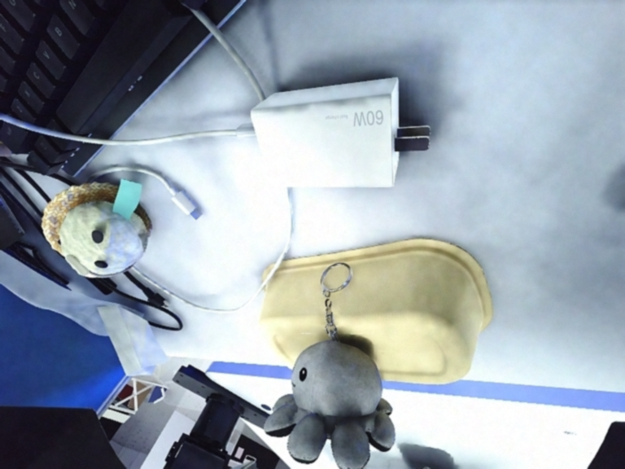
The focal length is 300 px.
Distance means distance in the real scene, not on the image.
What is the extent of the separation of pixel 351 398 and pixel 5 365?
44.6 centimetres

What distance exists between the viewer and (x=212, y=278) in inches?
11.89

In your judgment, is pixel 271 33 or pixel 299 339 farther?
pixel 299 339

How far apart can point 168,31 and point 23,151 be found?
0.556ft

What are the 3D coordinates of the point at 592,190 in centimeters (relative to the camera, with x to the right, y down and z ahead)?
(13.9, -2.2, 14.9)

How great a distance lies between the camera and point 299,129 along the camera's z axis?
140 millimetres

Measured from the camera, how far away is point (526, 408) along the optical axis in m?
0.287

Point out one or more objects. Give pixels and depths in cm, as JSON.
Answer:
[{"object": "white charger", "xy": [343, 142], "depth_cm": 13.8}, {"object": "pale yellow box", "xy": [436, 282], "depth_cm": 18.3}, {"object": "white cable", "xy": [227, 133], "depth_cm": 17.0}, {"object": "plush toy", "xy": [94, 232], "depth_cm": 21.4}, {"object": "black cables", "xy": [155, 298], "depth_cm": 34.8}]

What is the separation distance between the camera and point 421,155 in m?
0.163

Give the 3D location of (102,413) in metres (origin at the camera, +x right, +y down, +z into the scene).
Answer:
(-0.313, 0.266, 0.446)

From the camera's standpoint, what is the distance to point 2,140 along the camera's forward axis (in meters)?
0.207

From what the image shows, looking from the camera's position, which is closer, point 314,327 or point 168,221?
point 314,327

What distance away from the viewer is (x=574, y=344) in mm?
215

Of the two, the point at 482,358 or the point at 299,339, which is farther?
the point at 482,358

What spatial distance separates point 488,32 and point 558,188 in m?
0.085

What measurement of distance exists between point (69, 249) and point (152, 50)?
6.49 inches

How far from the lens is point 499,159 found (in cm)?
15.3

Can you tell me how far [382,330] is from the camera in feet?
0.613
